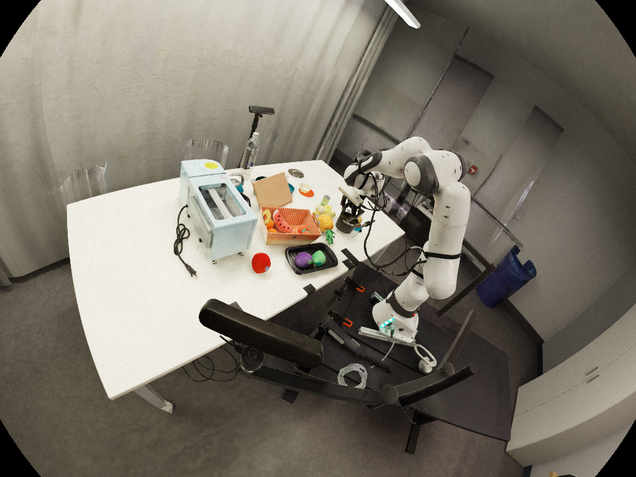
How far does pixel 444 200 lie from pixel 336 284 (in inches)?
64.79

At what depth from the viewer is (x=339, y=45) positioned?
1.824 meters

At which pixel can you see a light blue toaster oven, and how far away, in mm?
(227, 231), 853 mm

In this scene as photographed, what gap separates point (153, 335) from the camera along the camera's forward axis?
25.32 inches

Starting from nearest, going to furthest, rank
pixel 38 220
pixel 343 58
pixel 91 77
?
pixel 91 77, pixel 38 220, pixel 343 58

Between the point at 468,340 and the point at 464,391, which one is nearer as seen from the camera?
the point at 464,391

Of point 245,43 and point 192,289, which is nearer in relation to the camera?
point 192,289

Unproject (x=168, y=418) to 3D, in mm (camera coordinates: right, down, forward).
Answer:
(-815, 980, 956)

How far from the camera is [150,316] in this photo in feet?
2.232

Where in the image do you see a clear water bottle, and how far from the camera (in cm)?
[243,169], 136.1 cm

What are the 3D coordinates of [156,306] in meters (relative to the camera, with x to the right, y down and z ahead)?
(-0.548, 0.231, 0.714)

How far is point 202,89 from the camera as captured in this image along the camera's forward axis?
4.304ft

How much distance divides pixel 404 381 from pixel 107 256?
1268 mm

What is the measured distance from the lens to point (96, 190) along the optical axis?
3.737 ft

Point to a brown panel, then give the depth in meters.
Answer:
[271, 190], 1.295 meters

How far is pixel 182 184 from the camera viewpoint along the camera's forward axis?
101.2 centimetres

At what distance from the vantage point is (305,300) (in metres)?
1.929

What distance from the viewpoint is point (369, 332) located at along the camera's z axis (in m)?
0.927

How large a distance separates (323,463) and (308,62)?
2916mm

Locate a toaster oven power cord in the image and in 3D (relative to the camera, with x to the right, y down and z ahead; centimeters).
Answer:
(191, 271), at (-47.0, 12.1, 85.3)

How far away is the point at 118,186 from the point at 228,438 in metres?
1.650

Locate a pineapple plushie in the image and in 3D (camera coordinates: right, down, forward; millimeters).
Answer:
(323, 226), at (27, -62, 1295)
